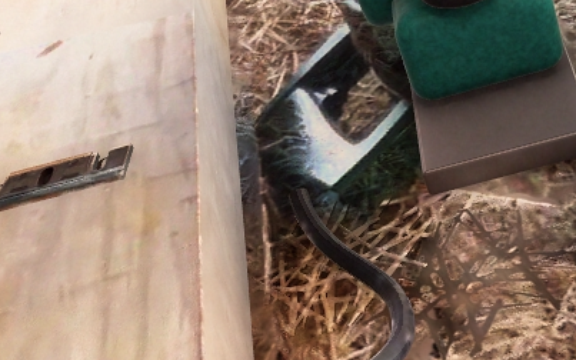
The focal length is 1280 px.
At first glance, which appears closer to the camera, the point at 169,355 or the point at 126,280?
the point at 169,355

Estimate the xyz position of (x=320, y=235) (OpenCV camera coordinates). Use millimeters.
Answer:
(14, 24, 554)

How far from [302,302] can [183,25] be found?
195 mm

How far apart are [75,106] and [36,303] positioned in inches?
6.38

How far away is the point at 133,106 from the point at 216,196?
0.254 ft

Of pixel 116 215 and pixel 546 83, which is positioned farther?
pixel 546 83

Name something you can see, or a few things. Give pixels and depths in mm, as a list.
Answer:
- dark slotted plate [29,182]: 591 mm
- green electric planer [476,77]: 626 mm

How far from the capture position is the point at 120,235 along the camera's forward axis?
21.03 inches

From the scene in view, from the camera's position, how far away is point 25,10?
782mm

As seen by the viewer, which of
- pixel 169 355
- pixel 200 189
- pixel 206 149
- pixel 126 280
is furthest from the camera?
pixel 206 149

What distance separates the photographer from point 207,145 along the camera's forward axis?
60.1 cm

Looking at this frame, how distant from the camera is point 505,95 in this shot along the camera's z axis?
24.57 inches

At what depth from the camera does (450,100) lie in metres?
0.636

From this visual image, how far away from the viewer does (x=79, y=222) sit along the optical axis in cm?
55.4

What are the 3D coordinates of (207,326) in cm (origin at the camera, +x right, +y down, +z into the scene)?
(-3.0, 5.4, 47.4)

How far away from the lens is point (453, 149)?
60.0 cm

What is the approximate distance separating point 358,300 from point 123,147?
0.428 feet

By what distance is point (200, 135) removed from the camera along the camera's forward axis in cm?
59.0
